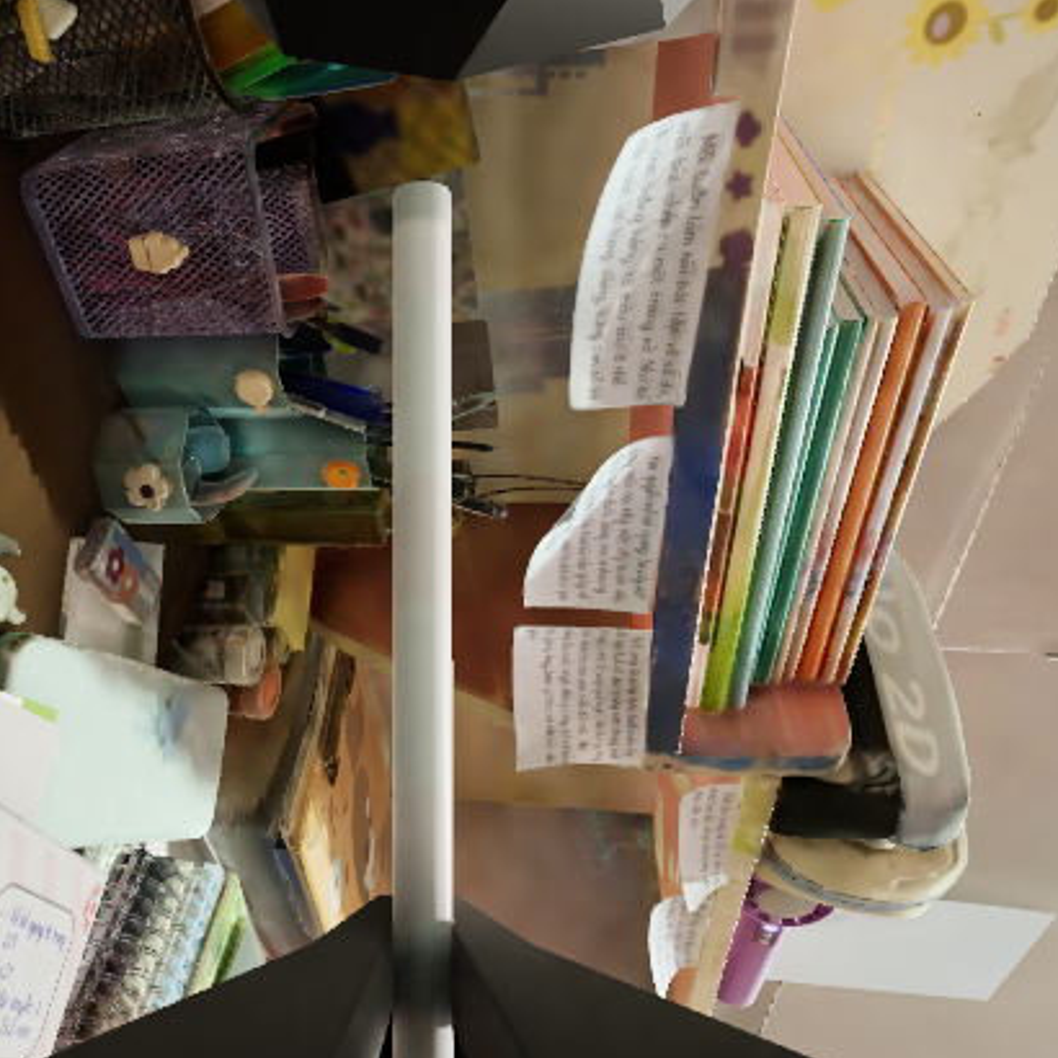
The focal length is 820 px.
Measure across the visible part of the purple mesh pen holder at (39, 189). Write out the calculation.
True size ≈ 12.5 cm
Opposite edges: (49, 258), (322, 211)
Size in pixels = sqrt((322 - 49)^2 + (258 - 211)^2) = 277 px
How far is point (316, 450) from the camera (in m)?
0.42
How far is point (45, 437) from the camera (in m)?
0.34
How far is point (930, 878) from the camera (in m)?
0.45
